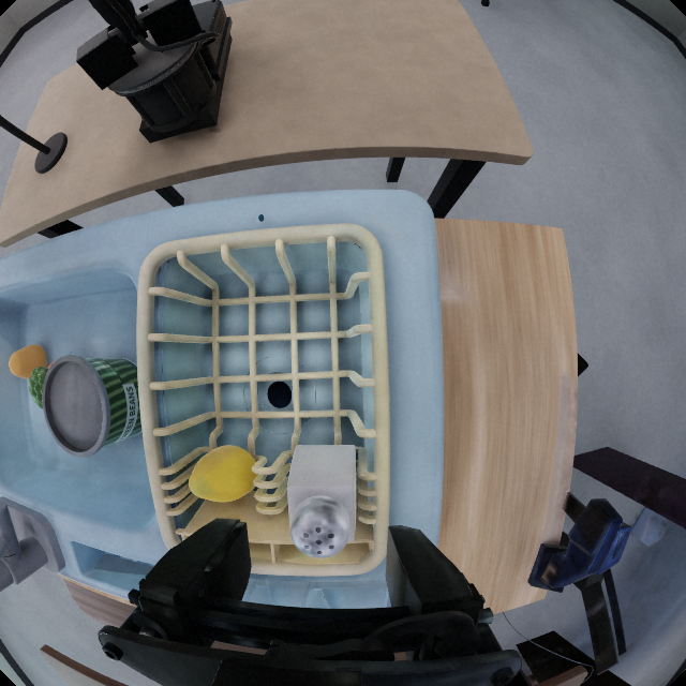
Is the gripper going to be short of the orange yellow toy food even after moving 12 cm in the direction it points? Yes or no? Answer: No
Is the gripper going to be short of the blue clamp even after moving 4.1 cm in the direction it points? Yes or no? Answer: Yes
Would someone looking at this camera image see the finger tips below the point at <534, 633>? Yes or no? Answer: No
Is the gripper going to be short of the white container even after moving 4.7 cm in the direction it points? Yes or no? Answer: No
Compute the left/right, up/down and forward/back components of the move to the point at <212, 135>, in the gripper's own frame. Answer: Left 13.7 cm, then up 32.1 cm, then forward 17.2 cm
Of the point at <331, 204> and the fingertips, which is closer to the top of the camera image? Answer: The point at <331, 204>
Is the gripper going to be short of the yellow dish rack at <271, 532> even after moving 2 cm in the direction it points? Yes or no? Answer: Yes
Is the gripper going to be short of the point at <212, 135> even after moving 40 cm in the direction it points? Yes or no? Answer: No
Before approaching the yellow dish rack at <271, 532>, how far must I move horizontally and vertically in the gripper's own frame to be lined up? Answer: Left 2.9 cm, then down 2.3 cm
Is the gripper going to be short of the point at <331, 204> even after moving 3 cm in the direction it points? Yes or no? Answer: Yes
